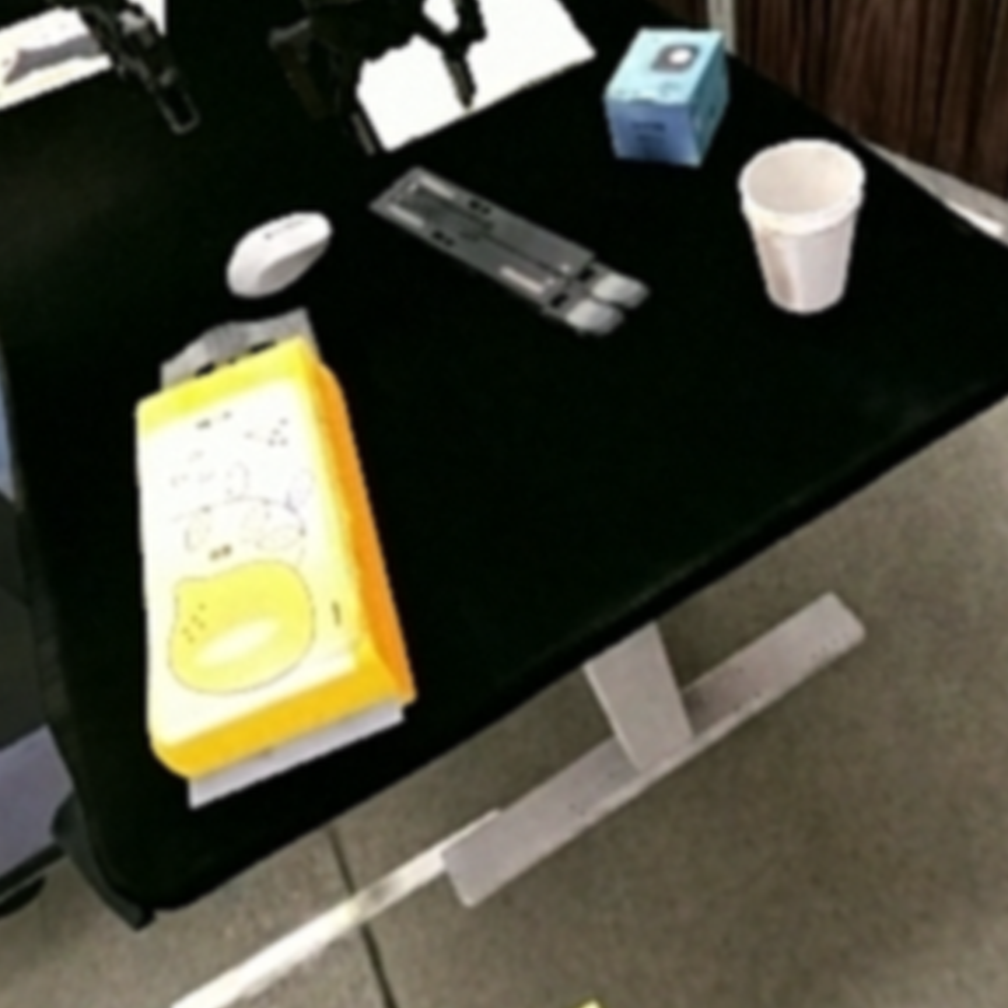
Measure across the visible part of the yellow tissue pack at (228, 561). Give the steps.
Actual size ≈ 14.2 cm
Opposite edges: (143, 582), (373, 526)
Apparent size = sqrt((373 - 143)^2 + (582 - 526)^2) = 237 px
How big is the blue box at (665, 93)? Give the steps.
Actual size ≈ 10.7 cm
Opposite edges: (665, 32), (665, 160)
Apparent size = 160 - 32 = 128 px
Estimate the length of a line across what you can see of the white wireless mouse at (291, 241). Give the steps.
Actual size ≈ 10.2 cm
Opposite edges: (231, 287), (324, 217)
Apparent size = sqrt((324 - 231)^2 + (287 - 217)^2) = 116 px
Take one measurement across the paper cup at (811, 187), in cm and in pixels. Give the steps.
Actual size ≈ 7.5 cm
Opposite edges: (742, 187), (861, 187)
Apparent size = 861 - 742 = 119 px
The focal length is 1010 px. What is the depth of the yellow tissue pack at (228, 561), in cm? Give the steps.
Distance from the camera = focal length * actual size / apparent size = 1010 * 14.2 / 237 = 60.5 cm
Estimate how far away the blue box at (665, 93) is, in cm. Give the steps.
Distance from the camera = focal length * actual size / apparent size = 1010 * 10.7 / 128 = 84.4 cm
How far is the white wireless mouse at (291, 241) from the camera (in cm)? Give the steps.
Distance from the camera = focal length * actual size / apparent size = 1010 * 10.2 / 116 = 88.8 cm
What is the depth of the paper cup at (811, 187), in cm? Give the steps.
Distance from the camera = focal length * actual size / apparent size = 1010 * 7.5 / 119 = 63.7 cm
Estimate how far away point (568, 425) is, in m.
0.696
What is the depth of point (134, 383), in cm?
83.6
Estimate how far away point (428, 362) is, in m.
0.767
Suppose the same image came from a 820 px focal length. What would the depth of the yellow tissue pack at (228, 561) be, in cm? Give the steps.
Distance from the camera = focal length * actual size / apparent size = 820 * 14.2 / 237 = 49.1 cm
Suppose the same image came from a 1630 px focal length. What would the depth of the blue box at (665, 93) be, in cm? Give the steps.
Distance from the camera = focal length * actual size / apparent size = 1630 * 10.7 / 128 = 136.3 cm
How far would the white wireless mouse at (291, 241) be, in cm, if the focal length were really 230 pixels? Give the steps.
Distance from the camera = focal length * actual size / apparent size = 230 * 10.2 / 116 = 20.2 cm
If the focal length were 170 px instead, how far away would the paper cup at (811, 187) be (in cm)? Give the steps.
Distance from the camera = focal length * actual size / apparent size = 170 * 7.5 / 119 = 10.7 cm
